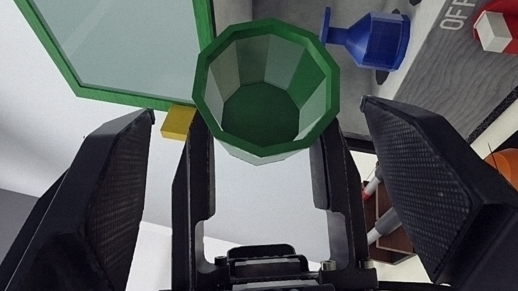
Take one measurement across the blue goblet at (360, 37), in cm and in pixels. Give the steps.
Actual size ≈ 6.6 cm
Edge pixels: (320, 32), (408, 44)
Apparent size = √((408 − 320)² + (44 − 32)²) = 89 px
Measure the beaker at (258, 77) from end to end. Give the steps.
Actual size ≈ 4.9 cm
Edge pixels: (223, 30), (310, 147)
Apparent size = √((310 − 223)² + (147 − 30)²) = 146 px
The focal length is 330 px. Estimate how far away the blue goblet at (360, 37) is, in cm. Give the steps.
Depth = focal length × actual size ÷ apparent size = 330 × 6.6 ÷ 89 = 24.5 cm
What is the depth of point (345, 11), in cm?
36.0
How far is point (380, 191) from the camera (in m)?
0.388
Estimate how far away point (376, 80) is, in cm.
32.5
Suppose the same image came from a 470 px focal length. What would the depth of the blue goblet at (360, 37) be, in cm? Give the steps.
Depth = focal length × actual size ÷ apparent size = 470 × 6.6 ÷ 89 = 34.9 cm
